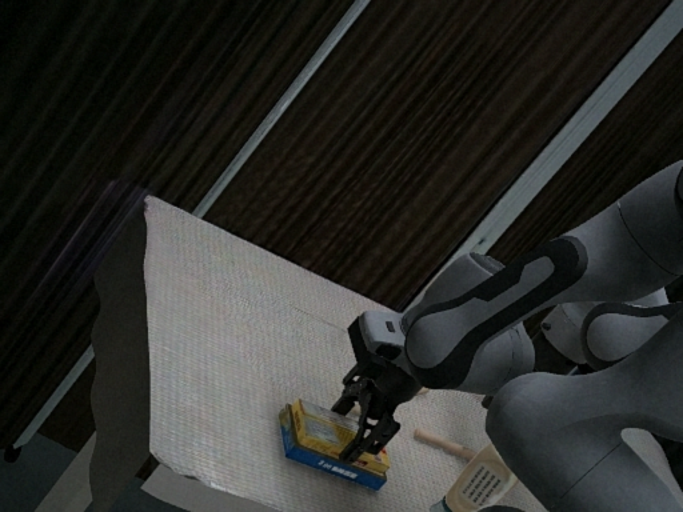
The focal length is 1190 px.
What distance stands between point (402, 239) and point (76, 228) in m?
0.604

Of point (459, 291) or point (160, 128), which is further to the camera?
point (160, 128)

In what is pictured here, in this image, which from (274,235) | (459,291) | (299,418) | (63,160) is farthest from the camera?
(274,235)

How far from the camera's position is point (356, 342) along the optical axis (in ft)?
5.060

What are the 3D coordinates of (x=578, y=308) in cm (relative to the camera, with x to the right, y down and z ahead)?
(34.2, 7.6, 171.2)

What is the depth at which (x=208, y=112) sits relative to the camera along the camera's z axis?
1897 millimetres

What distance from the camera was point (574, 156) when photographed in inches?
85.46

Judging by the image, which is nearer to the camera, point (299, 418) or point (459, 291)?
point (459, 291)

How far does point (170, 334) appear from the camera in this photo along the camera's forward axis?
162.9 centimetres

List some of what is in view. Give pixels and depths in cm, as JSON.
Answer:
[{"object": "yellow food packet", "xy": [334, 439], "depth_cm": 160.0}, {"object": "plain wooden drumstick", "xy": [436, 442], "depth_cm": 183.5}]

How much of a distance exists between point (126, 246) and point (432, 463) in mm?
581

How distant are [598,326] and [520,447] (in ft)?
1.326

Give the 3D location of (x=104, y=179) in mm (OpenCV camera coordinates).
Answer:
(-380, -123, 1901)

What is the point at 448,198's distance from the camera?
2161 millimetres

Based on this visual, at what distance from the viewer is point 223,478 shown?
1461 millimetres

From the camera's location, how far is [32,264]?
1.969m

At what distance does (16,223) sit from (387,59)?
668 millimetres

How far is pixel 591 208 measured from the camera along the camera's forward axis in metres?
2.311
